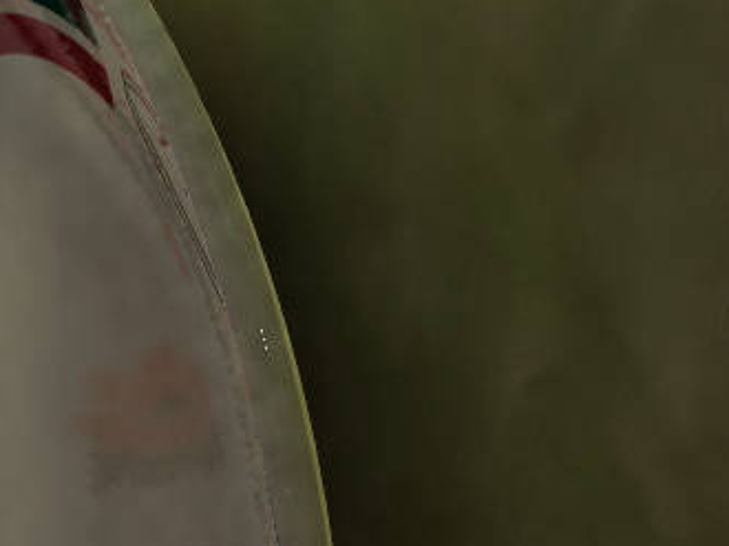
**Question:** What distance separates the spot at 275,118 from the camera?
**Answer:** approx. 13.9 centimetres

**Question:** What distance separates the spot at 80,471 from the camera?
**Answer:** approx. 17.9 centimetres

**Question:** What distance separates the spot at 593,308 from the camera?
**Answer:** approx. 10.3 centimetres

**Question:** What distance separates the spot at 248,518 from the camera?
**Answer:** approx. 13.9 centimetres

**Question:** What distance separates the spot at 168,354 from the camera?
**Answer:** approx. 15.2 centimetres

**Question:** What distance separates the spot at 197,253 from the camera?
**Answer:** approx. 13.9 centimetres

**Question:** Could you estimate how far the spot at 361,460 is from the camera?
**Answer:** approx. 13.3 centimetres

